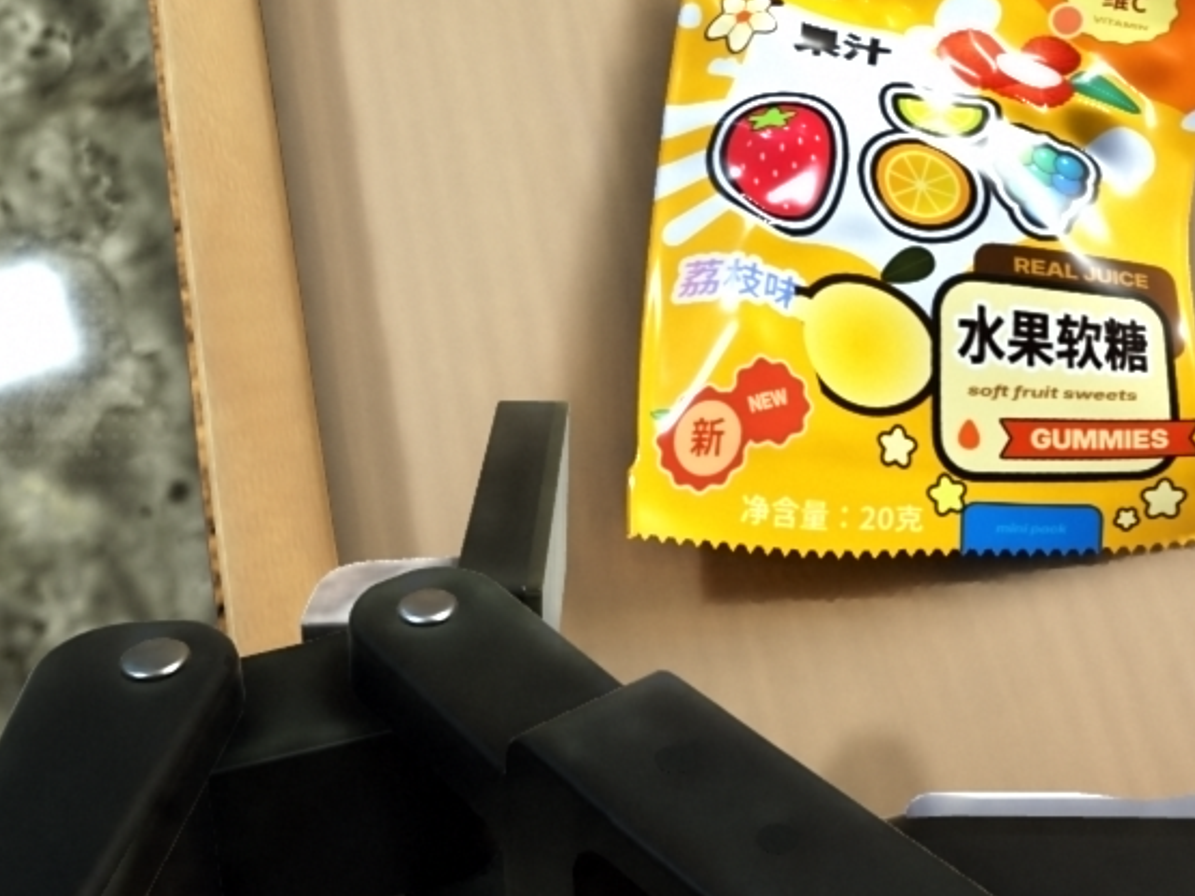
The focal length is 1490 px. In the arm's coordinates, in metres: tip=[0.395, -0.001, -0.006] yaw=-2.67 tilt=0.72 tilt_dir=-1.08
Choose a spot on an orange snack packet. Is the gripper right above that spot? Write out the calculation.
Orange snack packet: pixel (823, 184)
Where the gripper would land: (905, 512)
Offset right in the picture: about -0.013 m
Offset up in the picture: about 0.046 m
Picture right, in the arm's axes = (cos(yaw), sin(yaw)) = (cos(-2.67), sin(-2.67)) = (-0.891, -0.454)
Picture up, in the arm's axes = (-sin(yaw), cos(yaw)) = (0.454, -0.891)
Move = offset right * picture right + offset up * picture up = -0.013 * (-0.891, -0.454) + 0.046 * (0.454, -0.891) = (0.032, -0.035) m
Target = tip + move = (0.395, -0.001) + (0.032, -0.035) = (0.427, -0.036) m
Distance to move = sqrt(0.032^2 + (-0.035)^2) = 0.047 m
Lined up (within 0.02 m)? 0.047 >= 0.02, so no
